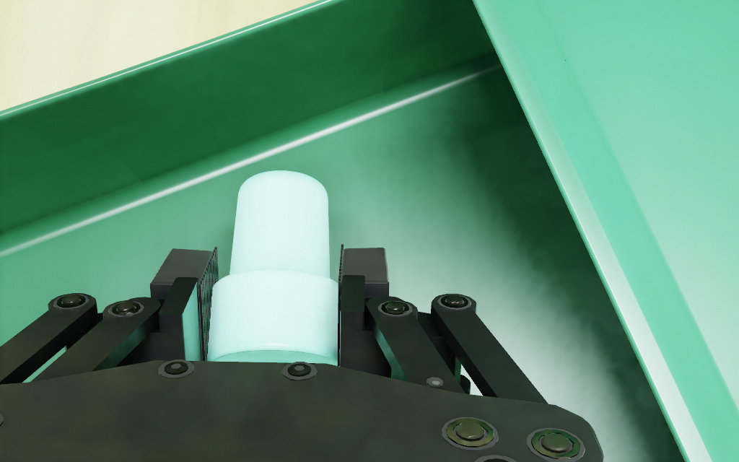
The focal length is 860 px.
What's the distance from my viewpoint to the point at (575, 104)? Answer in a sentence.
Seen from the camera, the point at (575, 104) lies at a depth of 14.8 cm.
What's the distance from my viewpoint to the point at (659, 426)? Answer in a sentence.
Seen from the camera, the point at (659, 426) lies at a depth of 20.5 cm.
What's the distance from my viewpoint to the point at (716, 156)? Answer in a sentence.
Seen from the camera, the point at (716, 156) lies at a depth of 14.7 cm.
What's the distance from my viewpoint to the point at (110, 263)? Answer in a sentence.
Seen from the camera, the point at (110, 263) lies at a depth of 21.5 cm.
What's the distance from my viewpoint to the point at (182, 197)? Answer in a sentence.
Seen from the camera, the point at (182, 197) lies at a depth of 21.9 cm.
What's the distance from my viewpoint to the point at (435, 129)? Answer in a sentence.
Seen from the camera, the point at (435, 129) lies at a depth of 22.3 cm.
